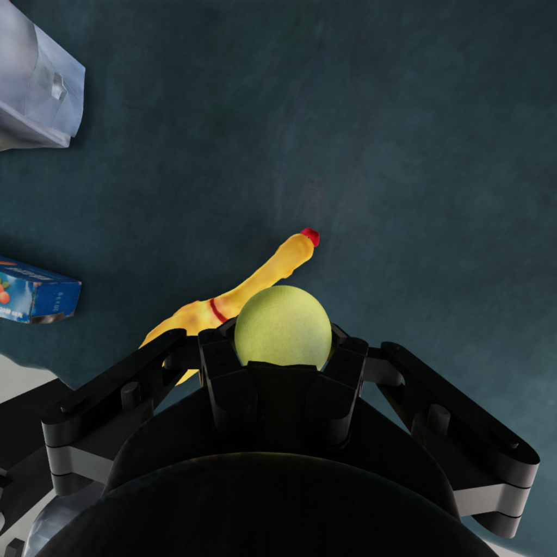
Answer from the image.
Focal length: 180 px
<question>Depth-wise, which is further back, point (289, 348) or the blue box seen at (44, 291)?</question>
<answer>The blue box seen at (44, 291)</answer>
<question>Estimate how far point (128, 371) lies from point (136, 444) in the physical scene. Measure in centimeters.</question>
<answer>Roughly 3 cm</answer>
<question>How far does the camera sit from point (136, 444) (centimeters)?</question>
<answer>Roughly 4 cm</answer>
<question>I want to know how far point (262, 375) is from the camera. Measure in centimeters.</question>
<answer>Roughly 7 cm</answer>
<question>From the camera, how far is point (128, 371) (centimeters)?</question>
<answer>Roughly 7 cm</answer>
